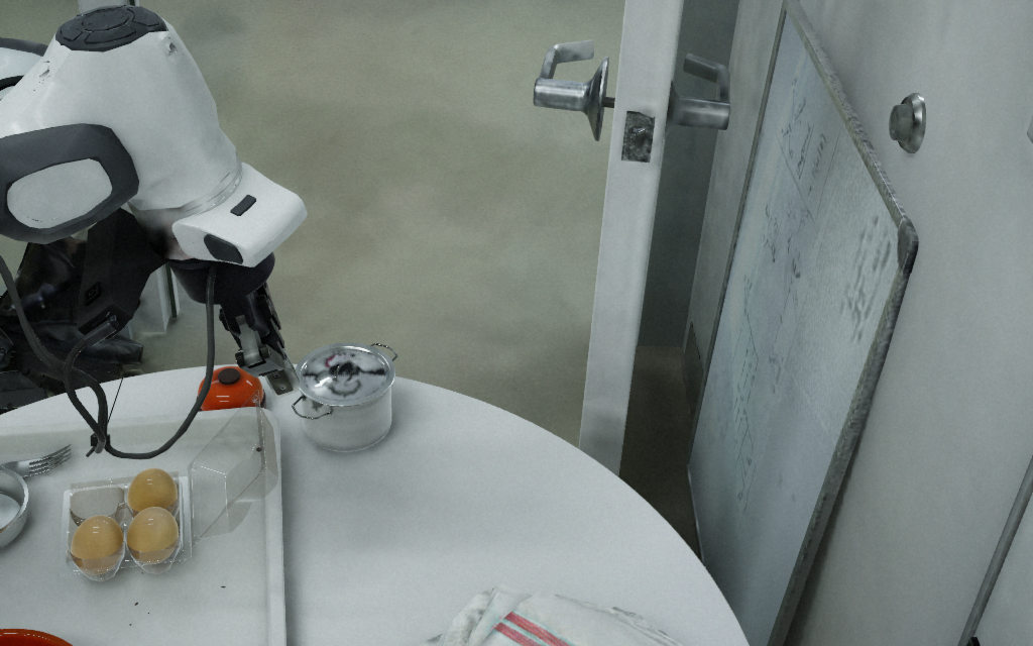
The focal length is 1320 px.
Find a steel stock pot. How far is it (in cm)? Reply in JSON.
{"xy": [343, 436], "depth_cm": 129.5}
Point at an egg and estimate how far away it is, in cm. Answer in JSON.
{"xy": [100, 532], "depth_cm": 112.3}
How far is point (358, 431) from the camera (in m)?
1.29
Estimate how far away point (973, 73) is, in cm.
121.3
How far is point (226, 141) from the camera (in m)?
0.97
